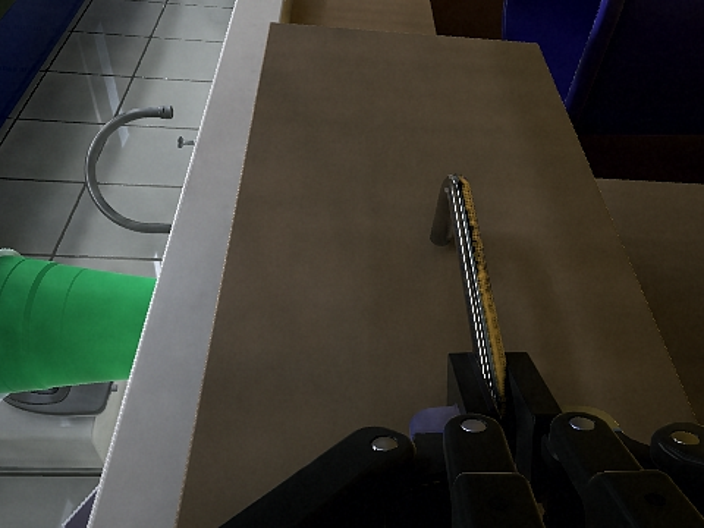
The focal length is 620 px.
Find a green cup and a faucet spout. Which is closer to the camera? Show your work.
Green cup: pixel (41, 336), depth: about 34.9 cm
Faucet spout: pixel (93, 188), depth: about 105.4 cm
Compare the depths: 34.9 < 105.4
Answer: green cup
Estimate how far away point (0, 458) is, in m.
0.82
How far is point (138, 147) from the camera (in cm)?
133.3
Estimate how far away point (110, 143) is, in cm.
133.3
